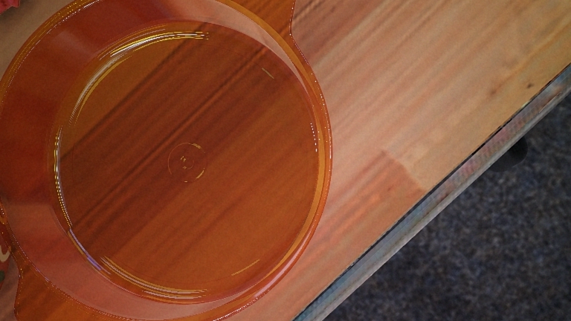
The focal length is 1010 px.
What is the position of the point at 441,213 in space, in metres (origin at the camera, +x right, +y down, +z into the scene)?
(0.122, 0.042, 0.791)

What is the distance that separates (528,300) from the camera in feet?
2.552

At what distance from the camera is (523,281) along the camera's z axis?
77.9 centimetres

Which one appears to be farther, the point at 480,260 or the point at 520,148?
the point at 480,260

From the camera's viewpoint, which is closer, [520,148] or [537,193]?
[520,148]

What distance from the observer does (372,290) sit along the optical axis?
79.4 centimetres

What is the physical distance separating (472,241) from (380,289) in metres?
0.081

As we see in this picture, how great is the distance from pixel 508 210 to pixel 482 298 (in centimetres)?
7.1

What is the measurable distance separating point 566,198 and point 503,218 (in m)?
0.051

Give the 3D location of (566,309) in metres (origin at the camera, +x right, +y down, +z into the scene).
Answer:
(0.217, 0.115, 0.774)

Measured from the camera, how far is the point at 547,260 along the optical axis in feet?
2.553

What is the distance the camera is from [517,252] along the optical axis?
30.76 inches

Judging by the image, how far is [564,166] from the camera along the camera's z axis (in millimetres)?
781

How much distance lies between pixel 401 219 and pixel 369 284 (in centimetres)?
5.7

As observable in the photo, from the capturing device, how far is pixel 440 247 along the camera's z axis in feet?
2.589

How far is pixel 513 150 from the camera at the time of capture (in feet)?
1.706

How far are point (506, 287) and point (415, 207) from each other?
0.306 ft

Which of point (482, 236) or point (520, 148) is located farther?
point (482, 236)

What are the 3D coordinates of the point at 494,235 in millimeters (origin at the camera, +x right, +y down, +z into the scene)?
(163, 59, 784)

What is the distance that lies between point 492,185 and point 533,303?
3.79 inches

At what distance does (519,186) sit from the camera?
30.88 inches
